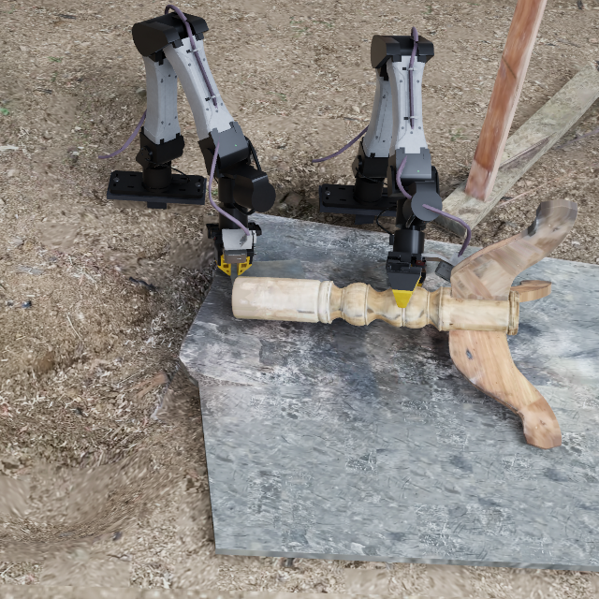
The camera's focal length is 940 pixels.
Q: is the camera less than 4.2 metres away from the reddish brown wooden post at [525, 28]
(Y/N)
A: Y
Q: Please determine whether point [510, 365] is closer to the camera than point [433, 275]. (Y/N)
A: Y
Q: i need the depth for point [245, 419]
In m, please.
A: Around 1.62 metres
Q: Say the depth of point [308, 360]. In m, please.
A: Around 1.73 metres
Q: What depth does the camera see point [248, 490] at (m)?
A: Around 1.51 metres
Q: What depth does the camera see point [470, 406] at (m)?
A: Around 1.68 metres
Q: What's the spatial distance between point [245, 419] and the reddish brown wooden post at [525, 28] (m)?
A: Around 0.93 metres
Q: Find the depth of point [563, 507]. In m, please.
A: Around 1.55 metres
